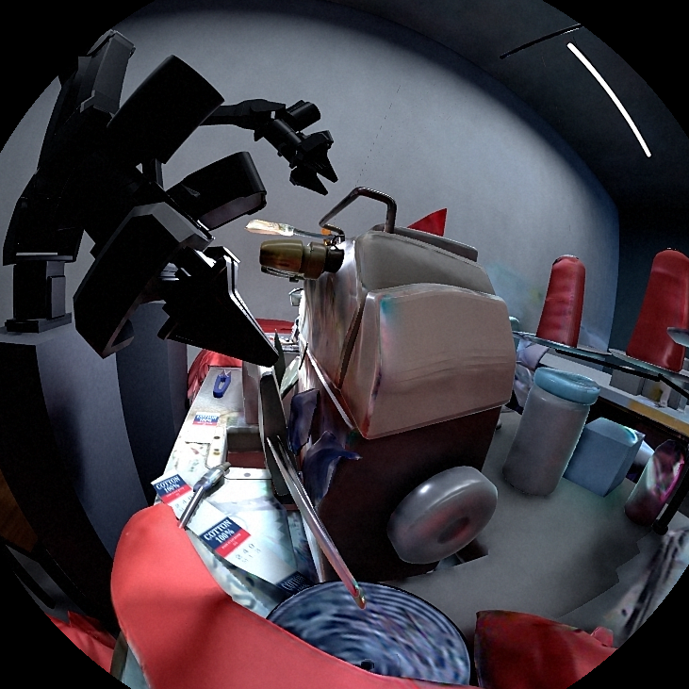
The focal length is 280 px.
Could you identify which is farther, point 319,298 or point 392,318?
point 319,298

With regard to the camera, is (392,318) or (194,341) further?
(194,341)

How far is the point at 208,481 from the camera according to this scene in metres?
0.188

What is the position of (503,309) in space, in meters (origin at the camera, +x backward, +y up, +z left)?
(-0.136, 0.020, -0.089)

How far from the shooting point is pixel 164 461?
49.0cm

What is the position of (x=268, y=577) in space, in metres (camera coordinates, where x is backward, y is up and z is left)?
(-0.113, -0.131, 0.044)

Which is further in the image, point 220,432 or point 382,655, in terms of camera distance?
point 220,432

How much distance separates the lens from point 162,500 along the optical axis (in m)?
0.159

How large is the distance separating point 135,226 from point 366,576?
236 mm

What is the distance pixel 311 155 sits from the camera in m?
0.432

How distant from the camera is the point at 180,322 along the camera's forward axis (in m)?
0.142

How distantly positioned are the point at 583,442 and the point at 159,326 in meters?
0.674

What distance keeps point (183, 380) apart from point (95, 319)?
1.883ft

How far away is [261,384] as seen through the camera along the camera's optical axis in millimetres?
180

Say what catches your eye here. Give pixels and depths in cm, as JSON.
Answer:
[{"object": "red thread cone", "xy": [565, 307], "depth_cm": 24.8}, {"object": "jar", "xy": [540, 445], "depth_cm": 20.4}, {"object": "sewing lamp", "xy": [258, 224], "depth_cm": 27.3}, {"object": "long metal tweezers", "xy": [332, 556], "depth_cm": 7.7}, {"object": "thick grey disc", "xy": [464, 504], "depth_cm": 11.5}]

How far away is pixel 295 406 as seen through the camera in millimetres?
152

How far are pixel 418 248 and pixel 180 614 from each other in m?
0.241

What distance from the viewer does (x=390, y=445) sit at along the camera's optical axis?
120mm
